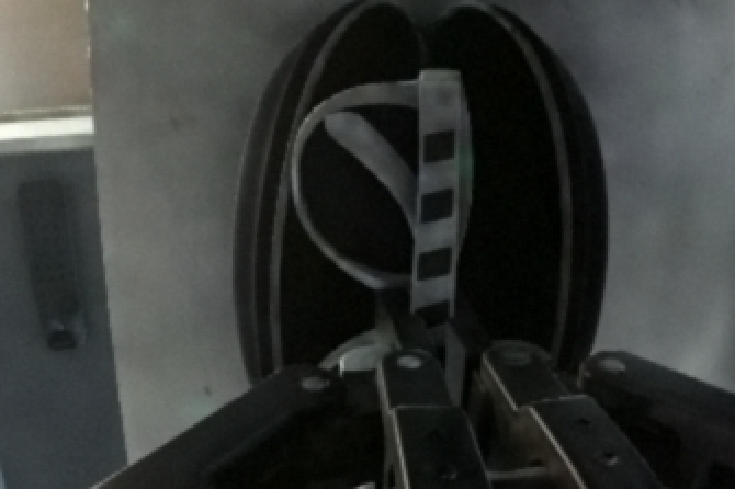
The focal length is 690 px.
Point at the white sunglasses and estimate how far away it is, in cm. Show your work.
Pixel: (371, 165)
Edges: (300, 222), (466, 222)
Size in pixels = 466 − 300 = 166 px
Real size ≈ 4.0 cm
Depth = focal length × real size / size in pixels = 690 × 4.0 / 166 = 16.6 cm
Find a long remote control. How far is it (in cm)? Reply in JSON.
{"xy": [42, 240], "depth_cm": 67.9}
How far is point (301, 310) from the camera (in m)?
0.233
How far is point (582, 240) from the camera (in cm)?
15.7
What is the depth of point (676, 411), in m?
0.102
